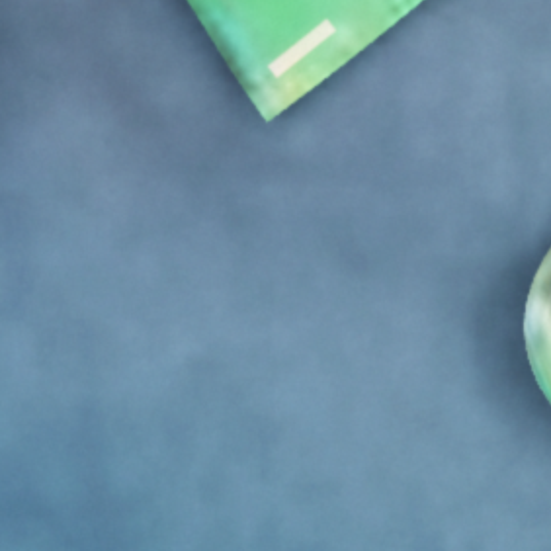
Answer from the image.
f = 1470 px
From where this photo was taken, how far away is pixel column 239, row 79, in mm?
Around 324 mm.
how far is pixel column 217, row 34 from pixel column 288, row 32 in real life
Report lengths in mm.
Around 15 mm.
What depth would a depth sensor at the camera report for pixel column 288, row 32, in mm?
Around 322 mm.
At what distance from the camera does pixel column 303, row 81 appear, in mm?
Around 324 mm.
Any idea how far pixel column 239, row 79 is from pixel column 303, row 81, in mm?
Around 14 mm.
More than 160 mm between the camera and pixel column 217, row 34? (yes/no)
Yes.
